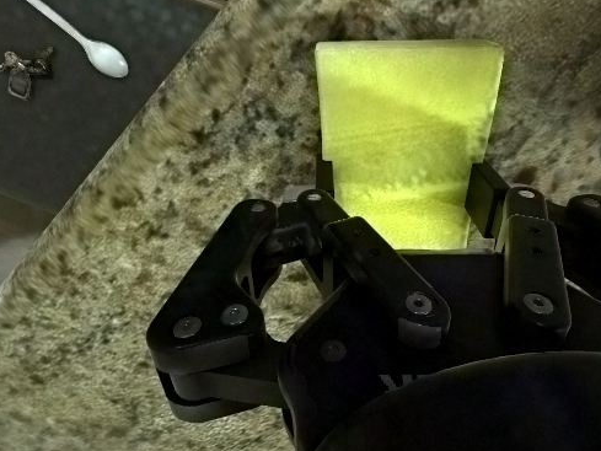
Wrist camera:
**Question:** I want to know how far the surface at [218, 75] is from the camera. [cm]
**Answer:** About 16 cm

**Question:** How far apart are the white plastic spoon at pixel [112, 60] and the surface at [218, 75] in real space, point to point, in cm?
**Answer:** About 38 cm

**Question:** Tell me how far into the scene the white plastic spoon at pixel [112, 60] sits, measured from the camera. [cm]
**Answer:** About 46 cm

**Question:** Which one is closer to the lens, the surface at [432, 310] or the surface at [39, 154], in this image?
**Answer:** The surface at [432, 310]

**Question:** How far off is the surface at [546, 106] from whoever took this picture, in cm?
**Answer:** About 16 cm

**Question:** How much farther off is the surface at [145, 359] than the surface at [537, 144], in cm?
**Answer:** About 11 cm

